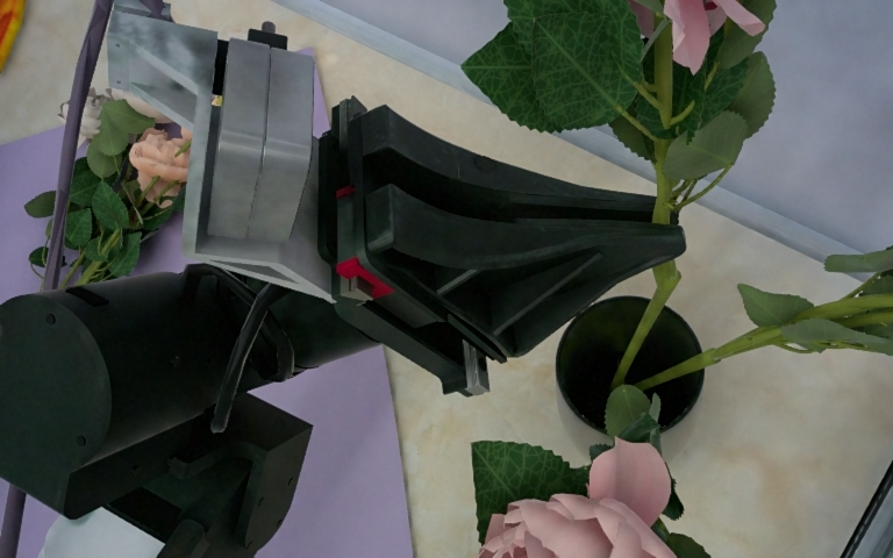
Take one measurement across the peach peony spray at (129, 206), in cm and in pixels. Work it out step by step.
Real span ≈ 7.0 cm
Endpoints: (101, 182), (159, 231)
Span in the image = √((159 − 101)² + (231 − 182)²) = 76 px
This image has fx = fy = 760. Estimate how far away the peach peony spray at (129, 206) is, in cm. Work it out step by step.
Distance from the camera = focal length × real span ÷ span in the image = 760 × 7.0 ÷ 76 = 70.0 cm
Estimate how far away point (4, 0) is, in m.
0.822
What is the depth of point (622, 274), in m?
0.292
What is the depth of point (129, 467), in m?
0.264
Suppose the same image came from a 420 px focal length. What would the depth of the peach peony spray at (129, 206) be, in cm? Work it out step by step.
Distance from the camera = focal length × real span ÷ span in the image = 420 × 7.0 ÷ 76 = 38.7 cm
